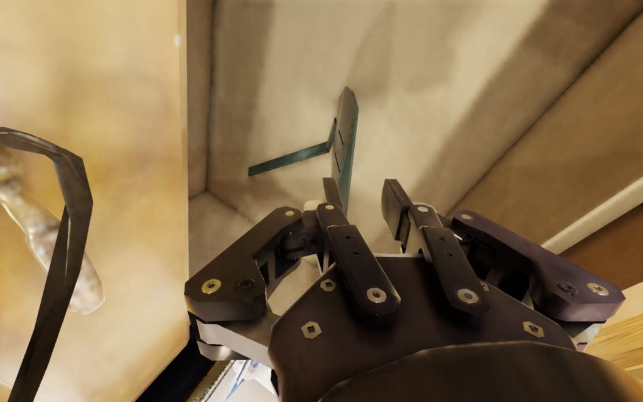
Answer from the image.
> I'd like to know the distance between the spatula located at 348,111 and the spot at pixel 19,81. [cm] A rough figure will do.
I get 23 cm.
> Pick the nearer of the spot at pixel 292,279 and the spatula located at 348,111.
The spatula located at 348,111.
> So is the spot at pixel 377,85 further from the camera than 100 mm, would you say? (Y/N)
Y
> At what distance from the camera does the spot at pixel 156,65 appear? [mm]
Approximately 120 mm.
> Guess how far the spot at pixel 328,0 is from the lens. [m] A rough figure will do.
I'd estimate 0.29 m.
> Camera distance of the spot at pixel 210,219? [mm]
It's roughly 535 mm from the lens.
